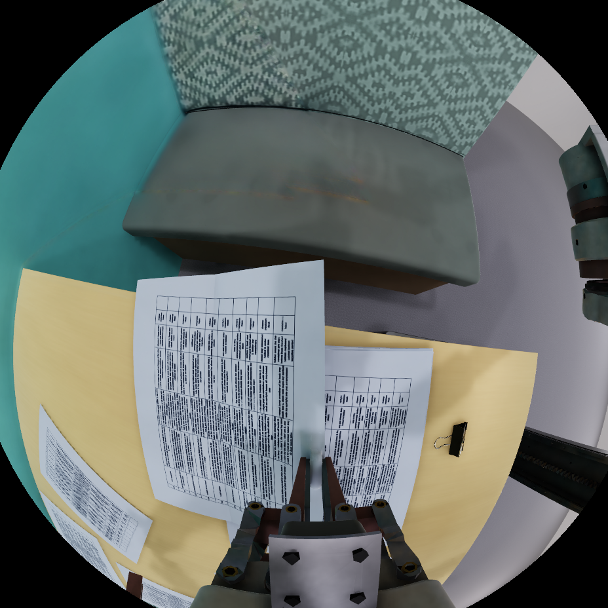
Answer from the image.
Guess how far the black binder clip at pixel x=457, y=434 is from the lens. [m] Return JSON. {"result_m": 0.206}
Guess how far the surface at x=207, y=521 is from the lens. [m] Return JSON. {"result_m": 0.189}
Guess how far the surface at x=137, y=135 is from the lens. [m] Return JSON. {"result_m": 0.458}
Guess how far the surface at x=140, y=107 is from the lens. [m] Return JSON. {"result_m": 0.403}
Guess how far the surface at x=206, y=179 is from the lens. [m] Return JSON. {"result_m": 0.560}
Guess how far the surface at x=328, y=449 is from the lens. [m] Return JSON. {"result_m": 0.200}
